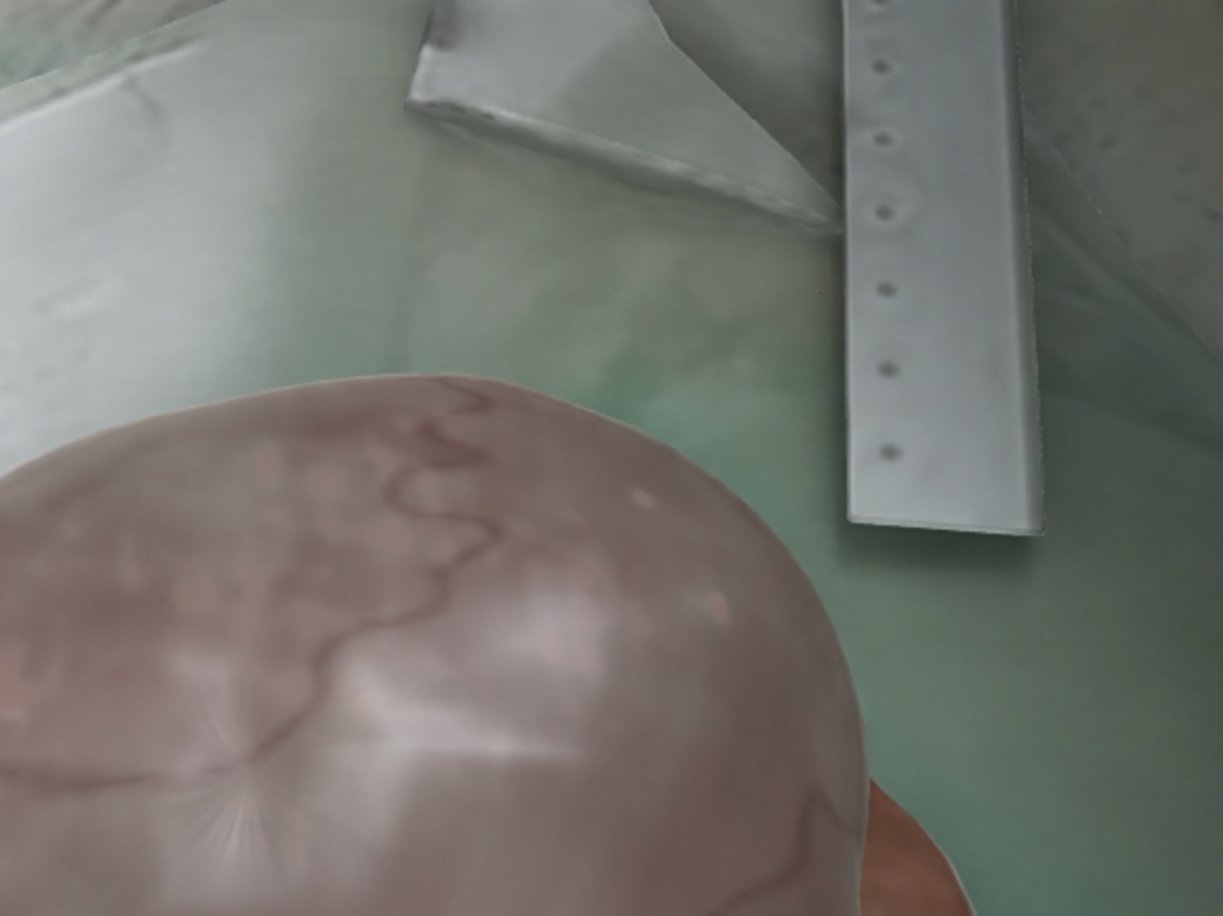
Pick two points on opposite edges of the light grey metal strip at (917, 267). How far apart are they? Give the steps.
Real span ~ 1.4 cm
Edge pixels: (845, 269), (1031, 266)
Span in pixels = sqrt((1031 - 845)**2 + (269 - 266)**2) = 186 px
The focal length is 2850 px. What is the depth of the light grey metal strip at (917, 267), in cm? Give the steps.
Depth = focal length * real span / span in pixels = 2850 * 1.4 / 186 = 21.5 cm
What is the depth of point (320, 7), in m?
0.23
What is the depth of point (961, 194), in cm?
21.1
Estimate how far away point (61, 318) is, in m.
0.21
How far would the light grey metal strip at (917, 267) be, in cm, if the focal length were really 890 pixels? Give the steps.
Depth = focal length * real span / span in pixels = 890 * 1.4 / 186 = 6.7 cm
